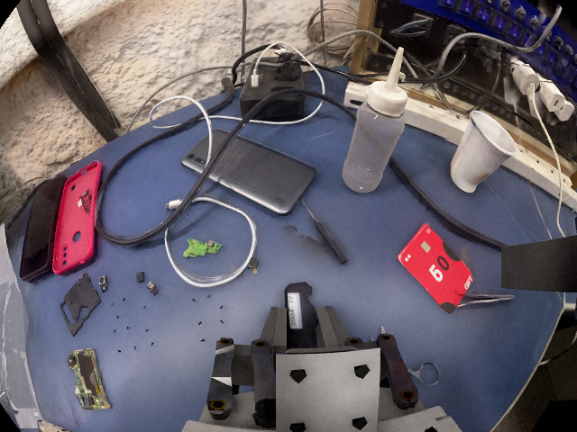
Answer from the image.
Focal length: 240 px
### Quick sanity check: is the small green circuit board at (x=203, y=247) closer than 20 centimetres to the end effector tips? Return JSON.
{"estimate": true}

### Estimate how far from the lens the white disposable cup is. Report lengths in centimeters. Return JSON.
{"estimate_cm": 21.5}

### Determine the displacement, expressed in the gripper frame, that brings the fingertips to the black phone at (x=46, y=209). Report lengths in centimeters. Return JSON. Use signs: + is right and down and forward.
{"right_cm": -36.2, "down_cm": -9.2, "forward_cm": 4.3}

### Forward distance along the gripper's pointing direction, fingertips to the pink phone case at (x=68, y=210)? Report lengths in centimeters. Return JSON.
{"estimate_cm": 6.1}

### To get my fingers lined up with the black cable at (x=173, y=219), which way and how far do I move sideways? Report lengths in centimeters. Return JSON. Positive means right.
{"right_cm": -11.4}

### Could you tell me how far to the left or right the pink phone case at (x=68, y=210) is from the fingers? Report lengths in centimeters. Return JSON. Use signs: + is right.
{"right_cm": -32.4}

